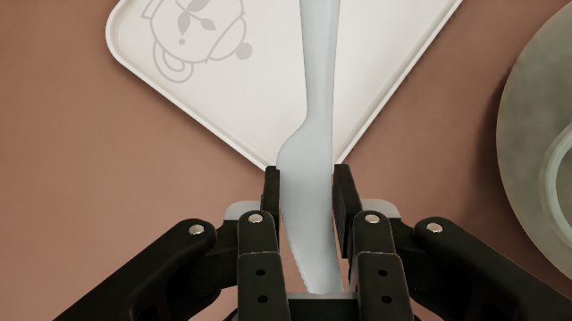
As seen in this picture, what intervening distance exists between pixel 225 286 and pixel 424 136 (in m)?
0.24

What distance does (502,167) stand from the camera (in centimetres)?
29.3

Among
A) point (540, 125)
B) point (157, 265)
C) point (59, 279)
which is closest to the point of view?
point (157, 265)

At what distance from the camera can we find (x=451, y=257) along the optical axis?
4.60 inches

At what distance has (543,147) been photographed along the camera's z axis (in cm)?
24.6

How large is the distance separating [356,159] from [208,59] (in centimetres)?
14.5

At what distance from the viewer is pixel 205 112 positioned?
32.8 centimetres

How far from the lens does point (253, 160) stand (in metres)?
0.32

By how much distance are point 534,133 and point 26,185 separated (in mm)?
378

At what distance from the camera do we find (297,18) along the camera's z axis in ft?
1.09

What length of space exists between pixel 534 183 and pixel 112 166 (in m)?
0.31

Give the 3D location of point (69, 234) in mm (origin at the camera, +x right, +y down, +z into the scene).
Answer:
(-175, 60, 328)

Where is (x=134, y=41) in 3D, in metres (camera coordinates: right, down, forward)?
(-0.125, -0.098, 0.334)

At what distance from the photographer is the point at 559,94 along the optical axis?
0.774ft

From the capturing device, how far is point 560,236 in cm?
20.4

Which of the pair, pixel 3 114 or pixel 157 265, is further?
pixel 3 114

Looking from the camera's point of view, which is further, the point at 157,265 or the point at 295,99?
the point at 295,99
